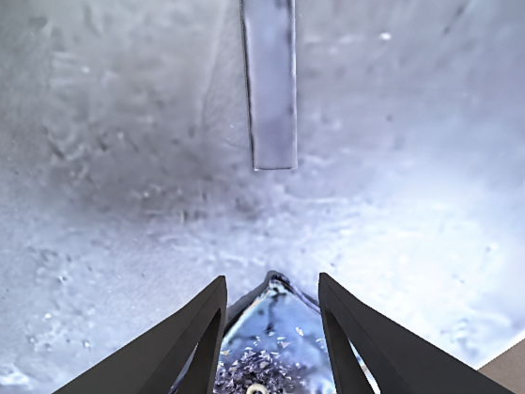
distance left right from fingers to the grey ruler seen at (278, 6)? 0.5 centimeters right
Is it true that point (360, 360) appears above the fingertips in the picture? no
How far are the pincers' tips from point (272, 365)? approx. 10.5 centimeters
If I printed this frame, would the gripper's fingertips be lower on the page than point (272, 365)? no
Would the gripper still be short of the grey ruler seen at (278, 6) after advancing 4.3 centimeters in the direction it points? yes
